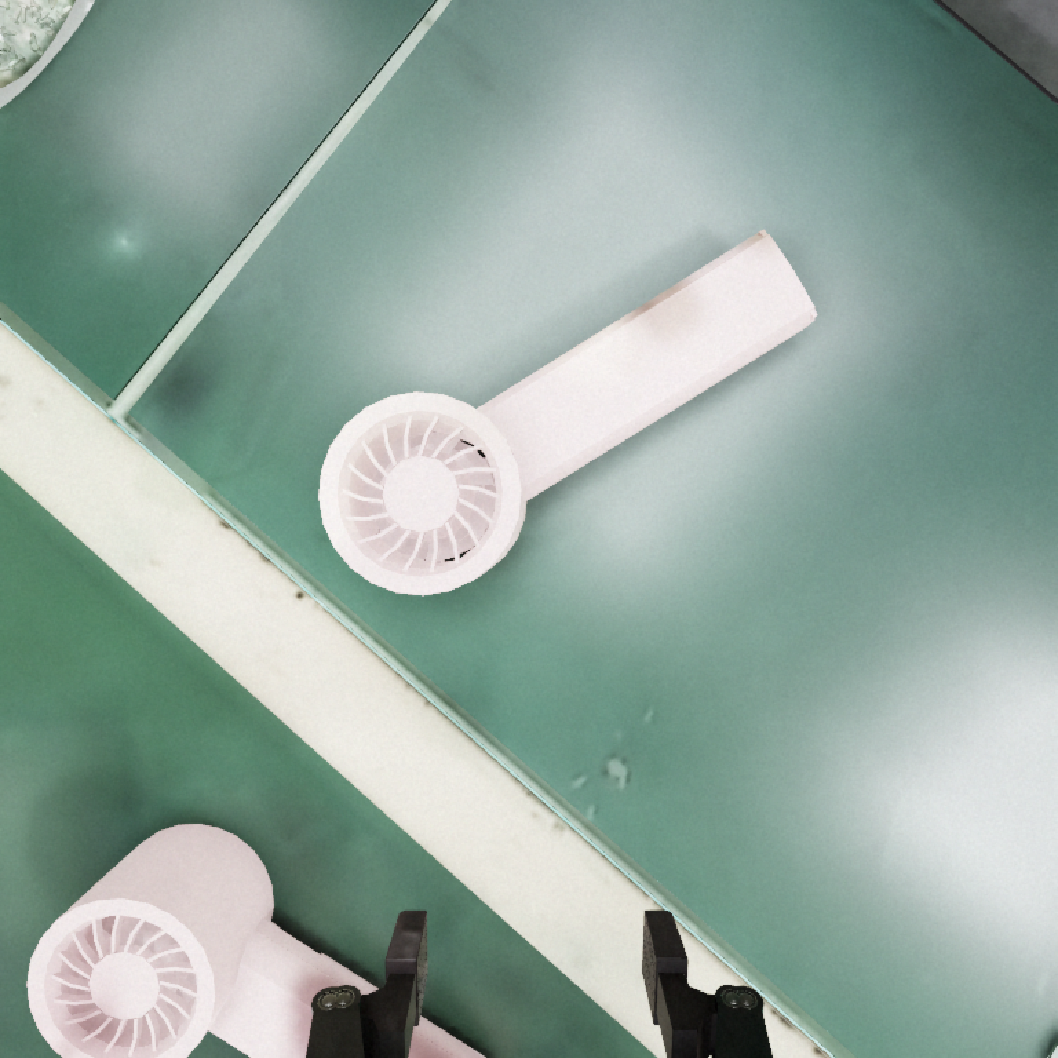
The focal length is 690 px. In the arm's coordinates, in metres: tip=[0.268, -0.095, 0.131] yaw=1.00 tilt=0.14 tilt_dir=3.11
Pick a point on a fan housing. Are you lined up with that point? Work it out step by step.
Fan housing: at (380, 486)
Spot straight below the gripper: (546, 814)
Gap right in the picture ≈ -0.048 m
Gap up in the picture ≈ 0.120 m
Picture right, in the arm's axes = (cos(yaw), sin(yaw)) = (cos(1.00), sin(1.00)) = (0.540, 0.841)
Picture up, in the arm's axes = (-sin(yaw), cos(yaw)) = (-0.841, 0.540)
Move = gap right × picture right + gap up × picture up = -0.048 × (0.540, 0.841) + 0.120 × (-0.841, 0.540) = (-0.127, 0.024) m
Goal = tip + move = (0.268, -0.095) + (-0.127, 0.024) = (0.141, -0.071) m
Distance to move = √((-0.127)² + 0.024²) = 0.129 m
Lined up (within 0.02 m)? 0.129 ≥ 0.02, so no
